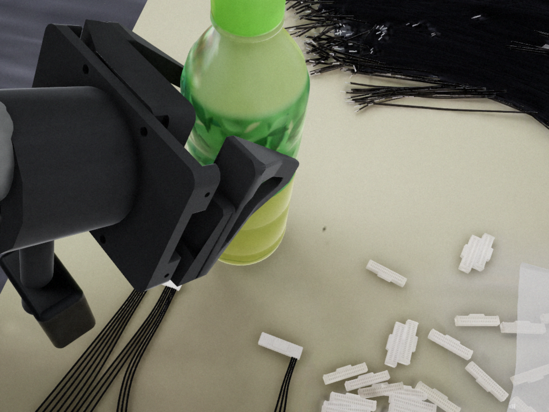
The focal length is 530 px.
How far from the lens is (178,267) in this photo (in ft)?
0.740

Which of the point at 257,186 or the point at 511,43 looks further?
the point at 511,43

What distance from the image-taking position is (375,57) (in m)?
0.479

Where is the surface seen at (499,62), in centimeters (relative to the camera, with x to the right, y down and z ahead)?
(19.9, -12.7, 47.2)

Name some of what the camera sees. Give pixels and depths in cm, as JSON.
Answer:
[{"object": "white connector", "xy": [375, 266], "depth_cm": 38.5}]

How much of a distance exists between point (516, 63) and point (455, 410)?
1.000 ft

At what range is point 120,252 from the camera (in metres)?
0.219

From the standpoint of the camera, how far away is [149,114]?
0.649 feet

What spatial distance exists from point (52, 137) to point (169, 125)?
0.151ft

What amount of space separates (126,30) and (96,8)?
4.860 feet

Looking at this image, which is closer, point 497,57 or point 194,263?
point 194,263

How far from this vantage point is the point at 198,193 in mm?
189

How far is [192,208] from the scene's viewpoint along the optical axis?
194 millimetres

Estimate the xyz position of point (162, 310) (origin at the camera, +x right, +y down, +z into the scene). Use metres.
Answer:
(-0.077, 0.072, 0.366)

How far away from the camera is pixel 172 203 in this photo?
0.193 metres

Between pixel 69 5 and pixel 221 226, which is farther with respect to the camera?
pixel 69 5

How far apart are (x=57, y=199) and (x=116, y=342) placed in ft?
0.669

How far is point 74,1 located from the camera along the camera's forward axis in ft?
5.152
